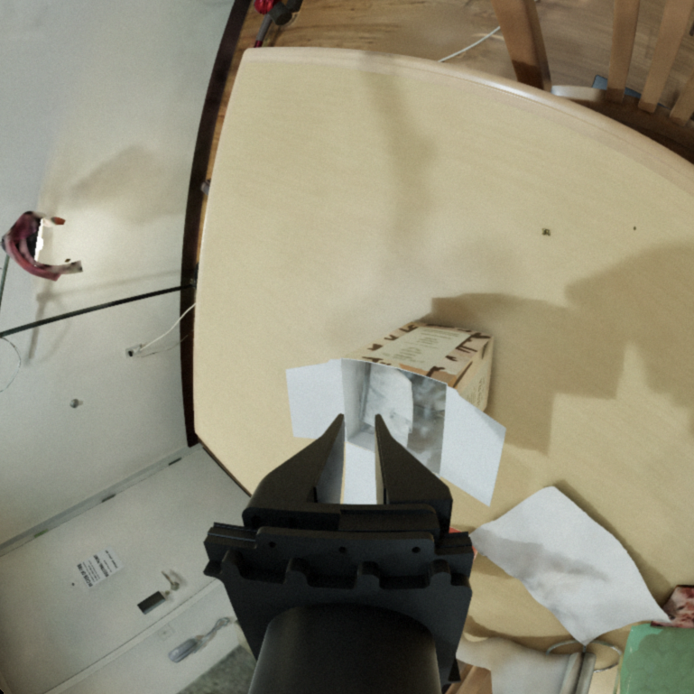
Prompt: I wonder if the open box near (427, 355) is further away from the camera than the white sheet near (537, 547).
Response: nope

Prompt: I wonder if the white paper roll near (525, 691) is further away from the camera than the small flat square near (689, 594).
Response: yep

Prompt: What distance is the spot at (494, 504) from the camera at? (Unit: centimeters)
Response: 32.6 cm

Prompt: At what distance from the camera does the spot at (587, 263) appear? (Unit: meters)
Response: 0.215 m

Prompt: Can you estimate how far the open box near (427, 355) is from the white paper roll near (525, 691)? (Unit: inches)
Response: 20.0 in

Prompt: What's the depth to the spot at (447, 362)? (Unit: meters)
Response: 0.228 m

